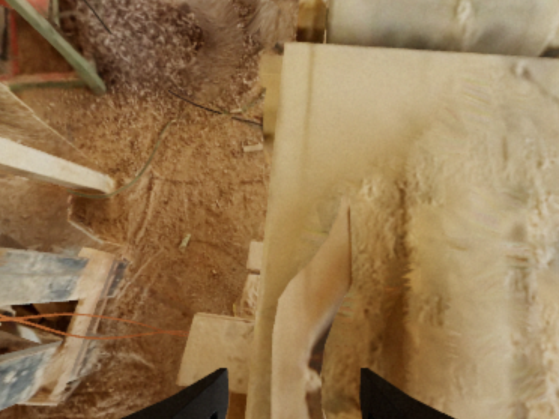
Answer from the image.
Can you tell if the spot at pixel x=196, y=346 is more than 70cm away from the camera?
no
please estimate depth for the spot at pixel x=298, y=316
14.8cm
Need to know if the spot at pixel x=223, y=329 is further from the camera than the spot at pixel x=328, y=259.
yes
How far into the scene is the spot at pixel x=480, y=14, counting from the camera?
20.6cm
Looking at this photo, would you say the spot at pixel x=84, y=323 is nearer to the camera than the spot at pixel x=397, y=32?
no
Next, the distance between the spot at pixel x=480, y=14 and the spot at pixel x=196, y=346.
40.6cm
